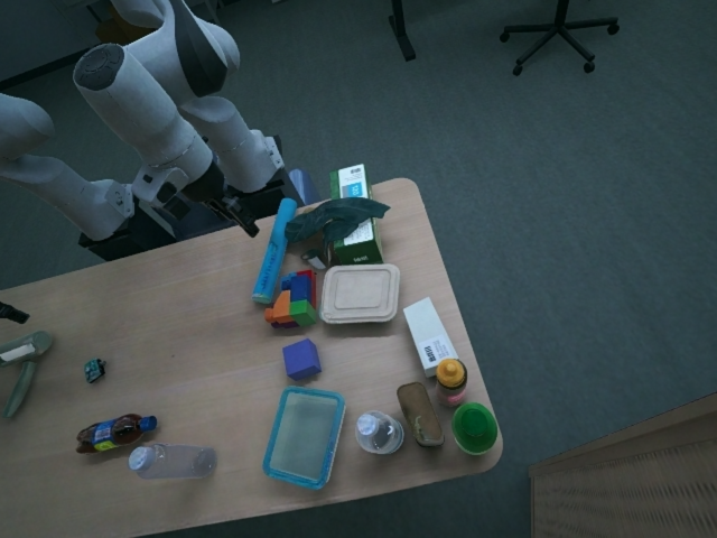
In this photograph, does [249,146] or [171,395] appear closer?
[171,395]

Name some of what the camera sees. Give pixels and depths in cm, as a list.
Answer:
- long blue rolled package [270, 271]: 86.8 cm
- teal rimmed container [308, 434]: 65.0 cm
- brown drink bottle [106, 430]: 74.2 cm
- clear bottle [188, 464]: 63.9 cm
- beige lidded container [344, 283]: 79.0 cm

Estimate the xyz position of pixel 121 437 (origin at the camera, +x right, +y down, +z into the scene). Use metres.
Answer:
(-0.471, 0.335, 0.734)

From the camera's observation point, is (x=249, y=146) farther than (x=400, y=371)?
Yes

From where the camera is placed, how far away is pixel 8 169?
903mm

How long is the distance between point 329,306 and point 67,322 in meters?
0.77

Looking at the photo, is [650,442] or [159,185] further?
[159,185]

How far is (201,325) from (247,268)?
176 mm

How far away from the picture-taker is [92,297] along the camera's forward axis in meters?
1.03

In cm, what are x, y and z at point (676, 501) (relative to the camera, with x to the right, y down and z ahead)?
(34.0, 24.9, 39.5)

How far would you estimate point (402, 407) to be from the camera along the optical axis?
1.978 feet

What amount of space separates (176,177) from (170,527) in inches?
24.68

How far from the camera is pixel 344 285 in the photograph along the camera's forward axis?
787 millimetres

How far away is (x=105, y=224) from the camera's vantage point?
1.10 metres

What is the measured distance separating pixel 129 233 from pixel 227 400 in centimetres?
67.8

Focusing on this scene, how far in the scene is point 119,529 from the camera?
0.70 m

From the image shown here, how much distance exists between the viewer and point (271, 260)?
2.890ft

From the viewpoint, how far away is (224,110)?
2.935 ft
